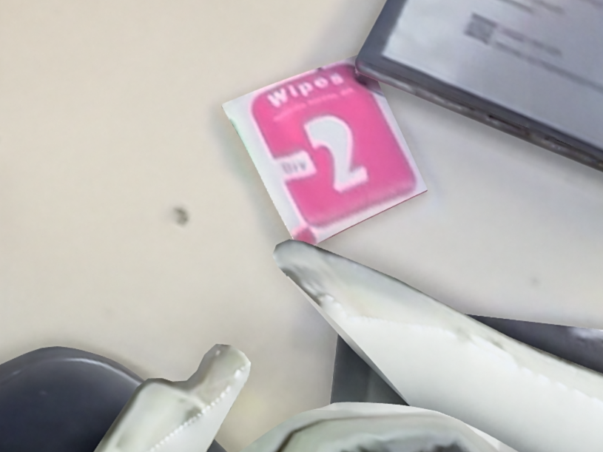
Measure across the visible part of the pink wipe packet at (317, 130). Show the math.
Physical size ≈ 3.3 cm
Edges: (291, 76), (361, 221)
Size in pixels = √((361 − 291)² + (221 − 76)²) = 161 px
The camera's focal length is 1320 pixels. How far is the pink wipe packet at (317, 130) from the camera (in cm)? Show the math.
Depth = focal length × physical size ÷ size in pixels = 1320 × 3.3 ÷ 161 = 27.1 cm
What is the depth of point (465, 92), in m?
0.263
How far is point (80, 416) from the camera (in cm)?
21.7
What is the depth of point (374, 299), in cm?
22.4
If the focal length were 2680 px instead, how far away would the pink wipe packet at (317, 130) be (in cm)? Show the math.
Depth = focal length × physical size ÷ size in pixels = 2680 × 3.3 ÷ 161 = 54.9 cm
